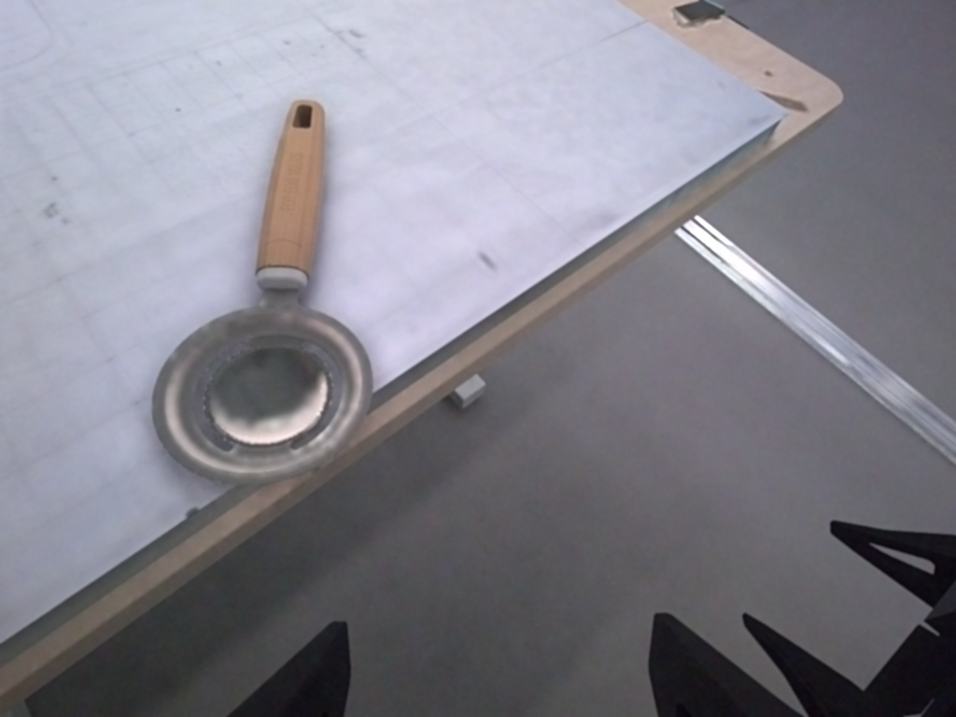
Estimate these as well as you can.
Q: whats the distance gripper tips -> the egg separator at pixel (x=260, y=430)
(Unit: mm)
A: The fingertips are 122 mm from the egg separator at pixel (x=260, y=430).
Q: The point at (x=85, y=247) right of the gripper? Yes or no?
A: no
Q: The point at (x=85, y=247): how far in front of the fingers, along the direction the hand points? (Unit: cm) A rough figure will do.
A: Roughly 14 cm.
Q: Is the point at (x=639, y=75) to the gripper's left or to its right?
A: That's right.
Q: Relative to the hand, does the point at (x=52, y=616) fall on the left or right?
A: The point at (x=52, y=616)? left.
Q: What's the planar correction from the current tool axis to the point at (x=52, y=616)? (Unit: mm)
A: To center the point at (x=52, y=616) on the tool axis, the gripper moves 139 mm left and 43 mm down.
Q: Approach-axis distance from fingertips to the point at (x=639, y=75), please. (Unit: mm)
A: I'd say 295 mm.
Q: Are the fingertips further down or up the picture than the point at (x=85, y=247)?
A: In the picture, the fingertips appear further down.
